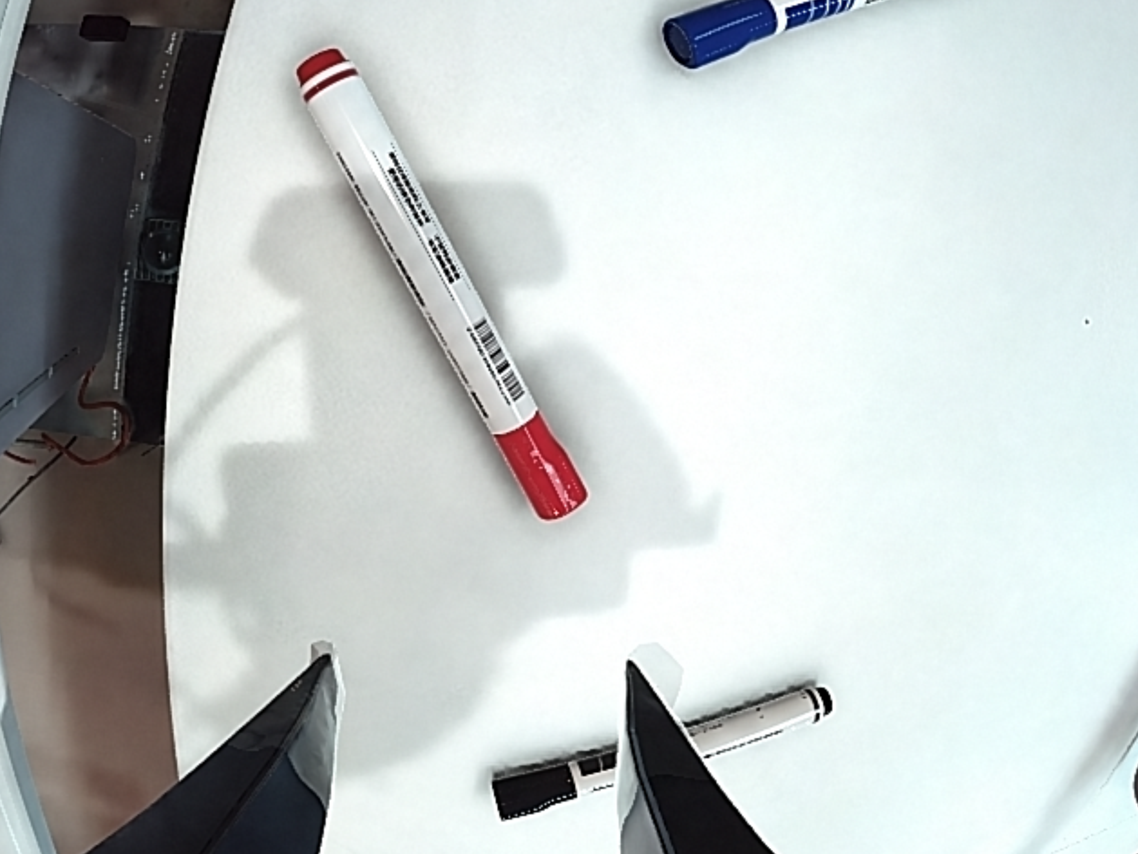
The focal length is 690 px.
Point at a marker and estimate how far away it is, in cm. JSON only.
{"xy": [368, 156], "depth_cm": 15.2}
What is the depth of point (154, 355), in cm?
71.8
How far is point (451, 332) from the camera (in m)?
0.17
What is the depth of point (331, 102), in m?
0.14
